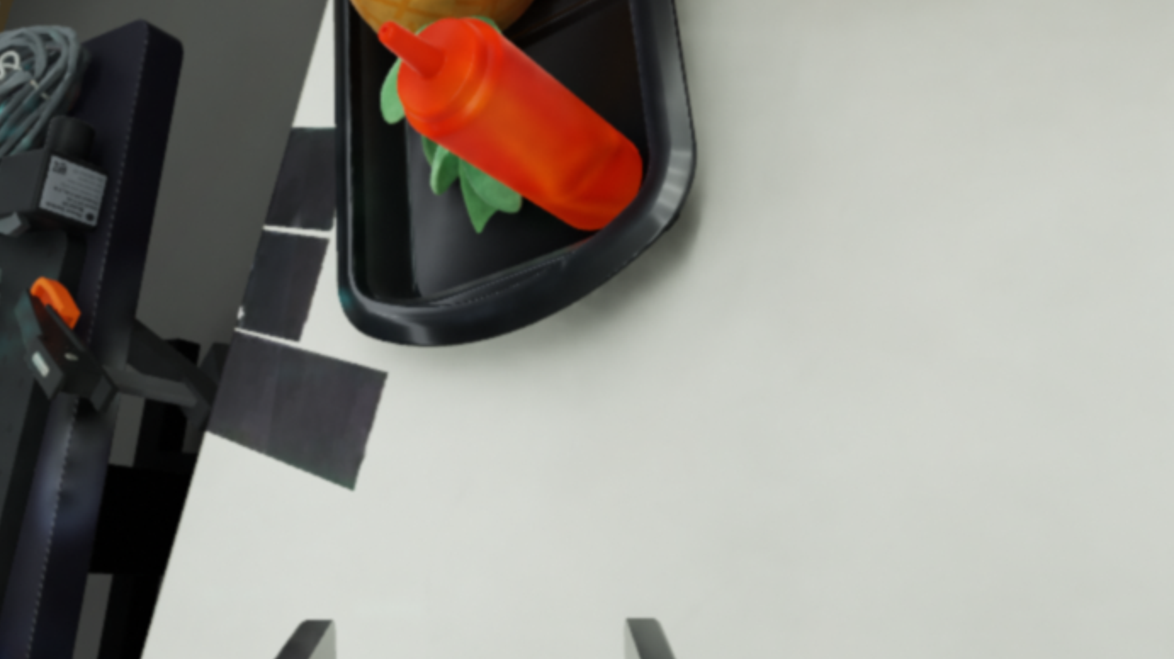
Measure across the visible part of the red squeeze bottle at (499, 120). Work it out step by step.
True size ≈ 3.5 cm
Edges: (467, 161), (542, 69)
Size in pixels = √((542 - 467)² + (161 - 69)²) = 119 px
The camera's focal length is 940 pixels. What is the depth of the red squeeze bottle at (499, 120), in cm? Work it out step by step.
Distance from the camera = focal length · true size / size in pixels = 940 · 3.5 / 119 = 27.6 cm
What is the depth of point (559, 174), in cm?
29.3
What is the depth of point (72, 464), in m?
0.50
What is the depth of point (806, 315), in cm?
28.3
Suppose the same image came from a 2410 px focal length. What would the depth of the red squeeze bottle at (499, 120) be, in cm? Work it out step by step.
Distance from the camera = focal length · true size / size in pixels = 2410 · 3.5 / 119 = 70.9 cm
